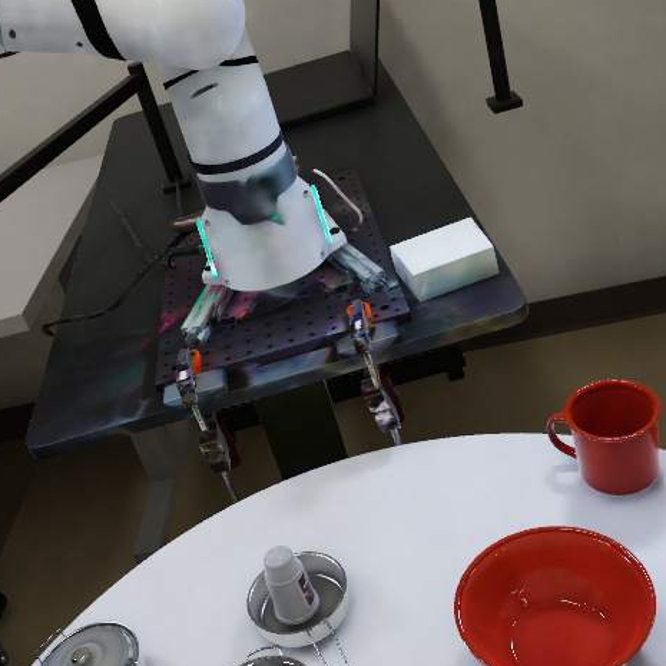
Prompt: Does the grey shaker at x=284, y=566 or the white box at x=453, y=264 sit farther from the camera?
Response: It would be the white box.

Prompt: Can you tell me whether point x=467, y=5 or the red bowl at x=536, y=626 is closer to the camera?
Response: The red bowl at x=536, y=626 is closer.

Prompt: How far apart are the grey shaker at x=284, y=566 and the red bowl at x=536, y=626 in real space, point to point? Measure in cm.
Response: Somewhere around 23.0 cm.

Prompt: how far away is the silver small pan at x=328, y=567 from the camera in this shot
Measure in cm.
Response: About 95.3 cm from the camera.

